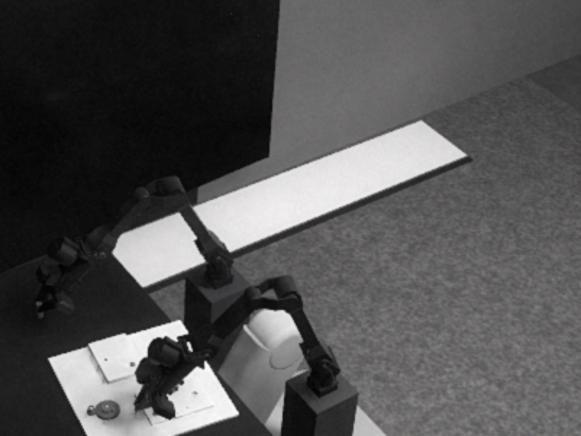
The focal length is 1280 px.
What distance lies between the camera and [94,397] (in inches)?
129.85

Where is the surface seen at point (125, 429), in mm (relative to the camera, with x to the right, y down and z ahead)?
(-418, 536, 3221)

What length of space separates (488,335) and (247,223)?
108.4 centimetres

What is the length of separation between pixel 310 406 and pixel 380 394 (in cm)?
116.8

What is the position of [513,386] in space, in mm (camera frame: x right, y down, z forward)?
(798, 601, 4548)

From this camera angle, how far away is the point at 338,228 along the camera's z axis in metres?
5.18

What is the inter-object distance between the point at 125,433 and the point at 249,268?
1789mm

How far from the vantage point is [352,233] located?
515.6 centimetres

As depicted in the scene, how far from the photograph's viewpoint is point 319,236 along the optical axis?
5.13 metres

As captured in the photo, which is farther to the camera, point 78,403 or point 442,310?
point 442,310

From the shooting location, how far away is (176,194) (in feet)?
11.12

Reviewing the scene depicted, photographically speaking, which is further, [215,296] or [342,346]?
[342,346]

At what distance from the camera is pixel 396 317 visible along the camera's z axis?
4.79 meters

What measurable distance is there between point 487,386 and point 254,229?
1171mm

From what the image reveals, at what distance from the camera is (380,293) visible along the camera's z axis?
4.89 meters

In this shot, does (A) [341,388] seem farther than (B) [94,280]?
No

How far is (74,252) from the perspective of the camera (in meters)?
3.41
